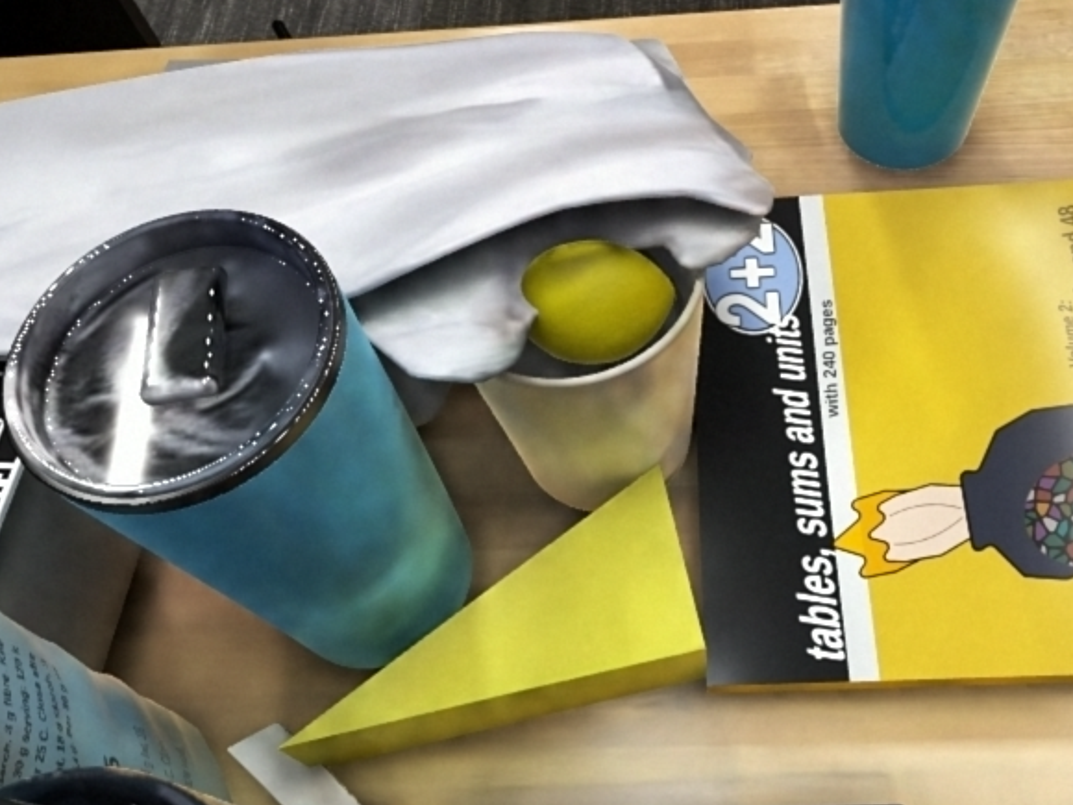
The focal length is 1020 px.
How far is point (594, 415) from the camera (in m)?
0.331
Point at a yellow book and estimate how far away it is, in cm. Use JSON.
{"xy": [903, 524], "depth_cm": 39.5}
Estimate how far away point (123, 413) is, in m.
0.259
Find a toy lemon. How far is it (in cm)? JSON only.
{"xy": [578, 293], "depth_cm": 31.3}
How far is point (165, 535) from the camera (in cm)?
25.3
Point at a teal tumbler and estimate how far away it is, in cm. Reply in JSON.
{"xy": [306, 533], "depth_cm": 27.5}
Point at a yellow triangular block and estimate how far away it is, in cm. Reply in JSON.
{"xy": [546, 624], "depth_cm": 36.2}
